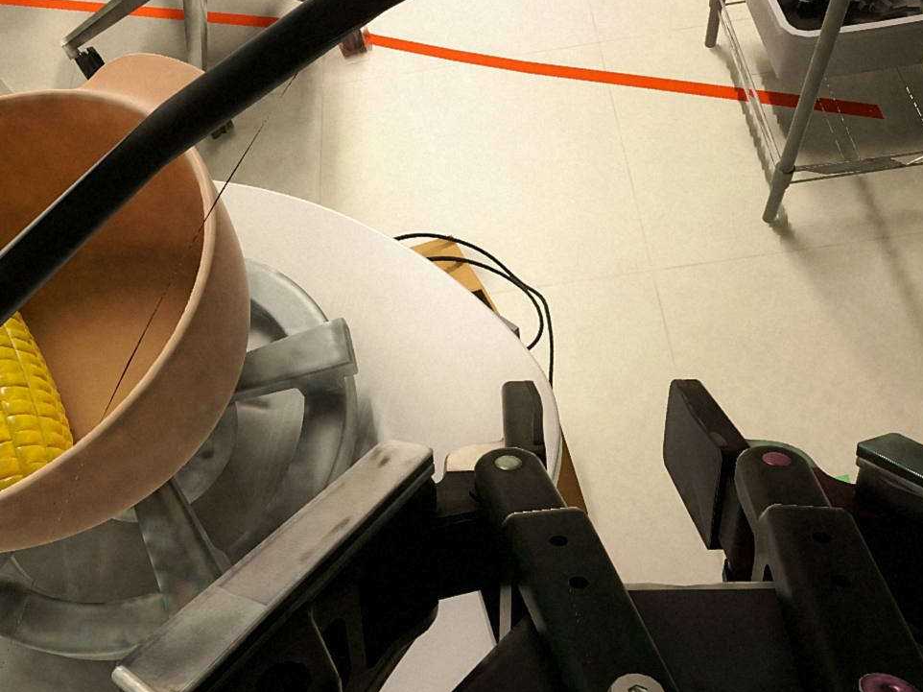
alignment offset from the gripper's centerline to point (188,252) = 113 mm to the left, 25 mm up
horizontal and vertical TCP correction for point (364,256) = 67 mm to the left, 15 mm up
gripper advance to level with point (491,352) = 63 mm
